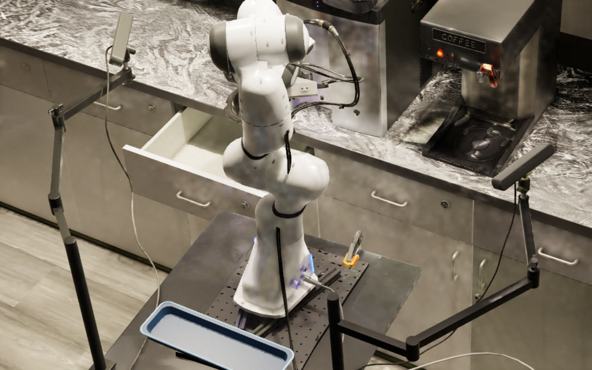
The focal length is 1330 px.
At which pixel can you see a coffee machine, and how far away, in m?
(496, 122), 3.619 m

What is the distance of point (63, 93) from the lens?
414.3 centimetres

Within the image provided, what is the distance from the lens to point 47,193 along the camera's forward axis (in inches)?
178.52

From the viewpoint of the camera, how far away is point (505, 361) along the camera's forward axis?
3.817m

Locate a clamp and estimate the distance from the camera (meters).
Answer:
(346, 261), 3.337 meters

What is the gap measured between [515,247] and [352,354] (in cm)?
64.0

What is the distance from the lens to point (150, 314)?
326.4cm

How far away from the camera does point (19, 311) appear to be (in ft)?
14.244

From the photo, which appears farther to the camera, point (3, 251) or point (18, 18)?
point (3, 251)

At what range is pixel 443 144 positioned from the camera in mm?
3573

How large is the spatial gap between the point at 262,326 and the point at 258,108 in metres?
0.599

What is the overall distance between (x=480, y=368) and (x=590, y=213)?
0.746 meters

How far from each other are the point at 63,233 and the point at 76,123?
49.85 inches

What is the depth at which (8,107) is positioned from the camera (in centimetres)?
434.6

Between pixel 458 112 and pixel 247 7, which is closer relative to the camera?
pixel 247 7

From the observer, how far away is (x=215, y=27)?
2.844 meters

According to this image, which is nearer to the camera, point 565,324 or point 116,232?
point 565,324

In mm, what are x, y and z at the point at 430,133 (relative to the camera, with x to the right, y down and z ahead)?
(368, -142, 3635)

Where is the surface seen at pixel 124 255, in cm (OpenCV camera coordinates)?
(-58.1, 23.8, 450.0)
